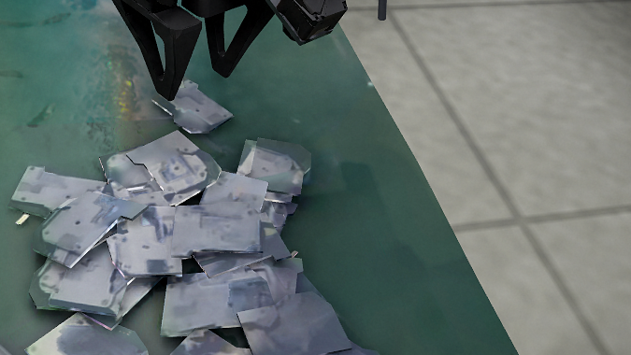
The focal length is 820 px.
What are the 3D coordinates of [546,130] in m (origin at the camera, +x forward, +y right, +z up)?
(1.851, 0.516, 0.106)

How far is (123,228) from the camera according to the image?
0.44m

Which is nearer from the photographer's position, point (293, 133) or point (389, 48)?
point (293, 133)

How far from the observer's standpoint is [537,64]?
6.735 ft

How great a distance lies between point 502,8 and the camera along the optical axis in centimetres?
224.5

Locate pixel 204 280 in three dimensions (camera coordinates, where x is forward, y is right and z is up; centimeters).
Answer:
(43.2, -5.8, -5.4)

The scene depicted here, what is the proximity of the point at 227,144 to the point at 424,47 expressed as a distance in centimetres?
158.2

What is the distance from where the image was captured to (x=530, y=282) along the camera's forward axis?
4.902 feet

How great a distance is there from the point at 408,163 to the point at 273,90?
0.368ft

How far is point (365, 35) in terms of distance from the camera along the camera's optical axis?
2.05 meters

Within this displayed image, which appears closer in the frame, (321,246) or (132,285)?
(132,285)

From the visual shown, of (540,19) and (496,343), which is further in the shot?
(540,19)

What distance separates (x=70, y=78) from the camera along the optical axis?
556mm

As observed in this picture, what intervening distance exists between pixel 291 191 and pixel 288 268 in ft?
0.19

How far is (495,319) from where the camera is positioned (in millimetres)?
447

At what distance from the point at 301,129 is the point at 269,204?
83 millimetres

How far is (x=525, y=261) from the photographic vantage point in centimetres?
153.3
